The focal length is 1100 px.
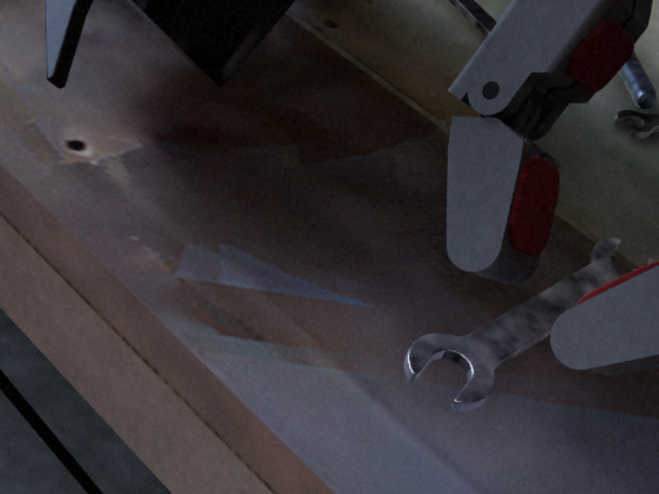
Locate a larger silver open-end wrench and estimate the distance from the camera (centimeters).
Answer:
(504,342), 34.8 centimeters

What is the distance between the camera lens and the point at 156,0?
0.421m

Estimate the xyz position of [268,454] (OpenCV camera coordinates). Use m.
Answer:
(-0.020, 0.067, 0.351)

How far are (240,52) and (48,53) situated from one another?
97mm

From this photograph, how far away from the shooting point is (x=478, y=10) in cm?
60.9

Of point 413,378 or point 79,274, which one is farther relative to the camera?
point 79,274

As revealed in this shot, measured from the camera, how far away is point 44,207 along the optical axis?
0.402m

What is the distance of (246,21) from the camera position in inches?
18.04

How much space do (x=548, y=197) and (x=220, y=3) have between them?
0.161m

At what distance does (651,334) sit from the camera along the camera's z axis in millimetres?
320

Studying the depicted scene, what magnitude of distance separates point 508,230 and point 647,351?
0.059m

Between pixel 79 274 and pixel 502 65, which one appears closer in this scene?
pixel 502 65

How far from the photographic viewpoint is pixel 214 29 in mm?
448

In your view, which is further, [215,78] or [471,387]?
[215,78]

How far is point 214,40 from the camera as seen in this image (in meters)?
0.450

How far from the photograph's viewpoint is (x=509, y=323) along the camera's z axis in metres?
0.355

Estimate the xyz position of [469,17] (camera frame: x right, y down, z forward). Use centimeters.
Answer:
(7.6, -12.4, 60.5)

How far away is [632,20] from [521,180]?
0.210 ft
